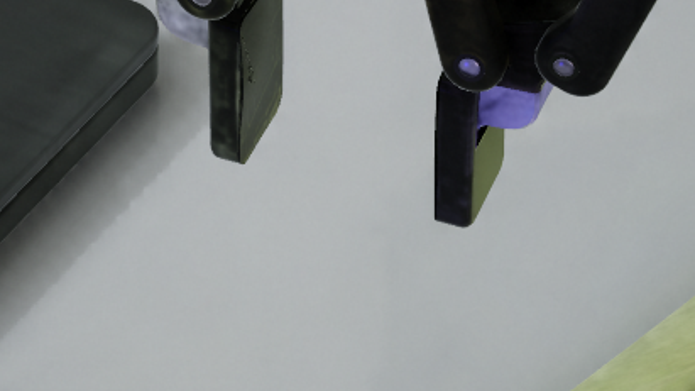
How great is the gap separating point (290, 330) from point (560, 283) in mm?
64

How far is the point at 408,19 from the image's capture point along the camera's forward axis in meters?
1.08

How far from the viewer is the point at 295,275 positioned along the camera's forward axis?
1.01m

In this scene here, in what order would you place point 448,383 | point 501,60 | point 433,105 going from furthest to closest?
1. point 433,105
2. point 448,383
3. point 501,60

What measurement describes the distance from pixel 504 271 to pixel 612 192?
0.04m

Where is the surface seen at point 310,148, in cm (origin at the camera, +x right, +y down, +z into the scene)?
(-0.9, -1.1, 104.1)

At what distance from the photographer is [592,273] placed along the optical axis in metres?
1.01

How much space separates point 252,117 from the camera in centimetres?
85.5

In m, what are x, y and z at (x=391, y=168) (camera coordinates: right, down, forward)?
(0.010, -0.006, 1.036)

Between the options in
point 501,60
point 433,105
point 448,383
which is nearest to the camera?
point 501,60

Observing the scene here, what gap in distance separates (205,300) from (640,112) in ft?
0.40

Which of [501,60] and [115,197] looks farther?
[115,197]

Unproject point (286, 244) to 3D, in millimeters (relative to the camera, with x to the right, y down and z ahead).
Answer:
(-14, 11, 1016)

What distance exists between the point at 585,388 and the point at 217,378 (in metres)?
0.09

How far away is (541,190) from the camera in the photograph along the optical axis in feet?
3.39

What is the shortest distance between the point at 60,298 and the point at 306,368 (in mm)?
60

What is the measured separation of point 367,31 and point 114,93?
0.07 meters

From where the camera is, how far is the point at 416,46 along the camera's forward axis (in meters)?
1.07

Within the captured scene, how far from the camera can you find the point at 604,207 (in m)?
1.03

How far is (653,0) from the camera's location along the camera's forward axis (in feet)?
2.58

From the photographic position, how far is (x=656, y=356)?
95.1 centimetres

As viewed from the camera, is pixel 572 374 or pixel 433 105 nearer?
pixel 572 374

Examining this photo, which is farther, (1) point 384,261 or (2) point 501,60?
(1) point 384,261
